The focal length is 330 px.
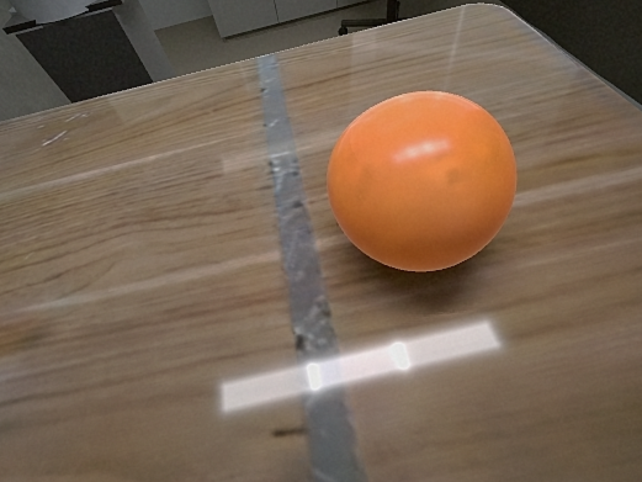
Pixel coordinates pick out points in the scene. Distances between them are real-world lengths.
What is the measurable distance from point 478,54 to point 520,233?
6.55 inches

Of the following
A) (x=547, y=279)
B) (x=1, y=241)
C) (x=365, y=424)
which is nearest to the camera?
(x=365, y=424)

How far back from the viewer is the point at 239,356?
0.506 ft

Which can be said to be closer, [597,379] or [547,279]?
[597,379]

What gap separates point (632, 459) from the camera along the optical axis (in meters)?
0.12

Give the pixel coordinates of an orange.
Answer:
(399, 181)

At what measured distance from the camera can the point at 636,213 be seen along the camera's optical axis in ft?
0.56

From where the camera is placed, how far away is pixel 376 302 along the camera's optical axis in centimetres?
16.1

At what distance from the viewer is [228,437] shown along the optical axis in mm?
138

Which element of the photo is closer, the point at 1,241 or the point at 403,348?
the point at 403,348

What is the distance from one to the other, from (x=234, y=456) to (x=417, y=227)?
113 millimetres

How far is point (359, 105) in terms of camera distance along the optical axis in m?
0.24

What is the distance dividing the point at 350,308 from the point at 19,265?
0.21 m

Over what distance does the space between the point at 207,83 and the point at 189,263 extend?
18.6 cm

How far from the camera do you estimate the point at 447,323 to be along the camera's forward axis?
152 millimetres

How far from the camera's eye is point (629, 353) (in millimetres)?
139

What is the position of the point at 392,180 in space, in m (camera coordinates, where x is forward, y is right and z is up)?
(0.114, 0.024, 0.021)

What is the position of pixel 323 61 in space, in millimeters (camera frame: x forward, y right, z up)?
(280, 2, 157)
